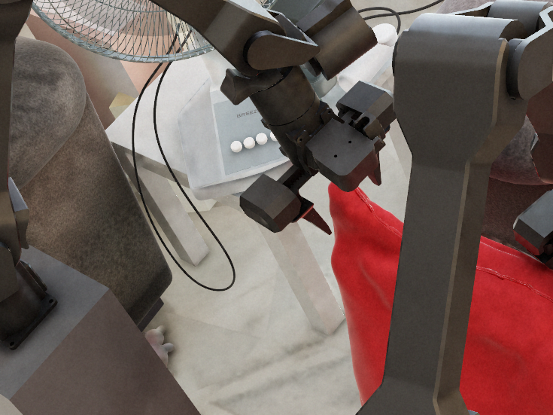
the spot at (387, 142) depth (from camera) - 2.03 metres.
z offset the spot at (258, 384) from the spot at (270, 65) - 0.74 metres.
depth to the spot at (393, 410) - 0.71 metres.
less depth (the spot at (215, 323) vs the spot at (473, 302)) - The spot at (473, 302).
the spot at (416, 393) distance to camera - 0.70 metres.
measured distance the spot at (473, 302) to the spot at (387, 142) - 0.96 metres.
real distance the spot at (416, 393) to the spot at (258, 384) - 1.09 metres.
